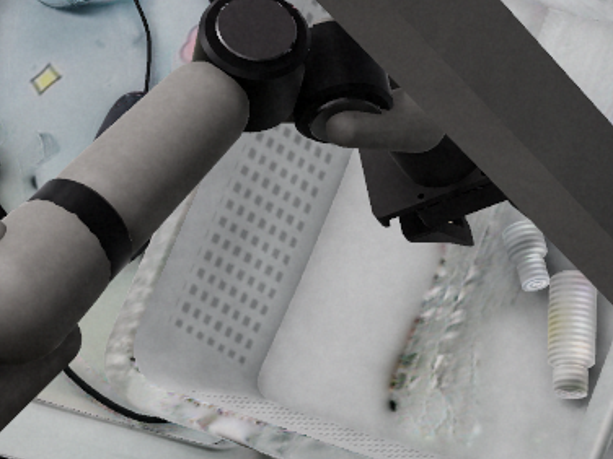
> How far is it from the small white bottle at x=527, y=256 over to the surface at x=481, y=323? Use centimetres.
around 5 cm
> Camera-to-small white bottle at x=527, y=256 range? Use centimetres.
around 317 cm
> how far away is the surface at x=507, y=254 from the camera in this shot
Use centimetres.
around 318 cm
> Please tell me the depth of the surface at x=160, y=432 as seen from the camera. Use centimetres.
around 325 cm
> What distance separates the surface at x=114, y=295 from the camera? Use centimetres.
around 329 cm
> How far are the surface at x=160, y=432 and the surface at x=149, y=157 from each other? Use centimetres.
around 39 cm
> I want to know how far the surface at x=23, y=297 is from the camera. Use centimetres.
around 282 cm
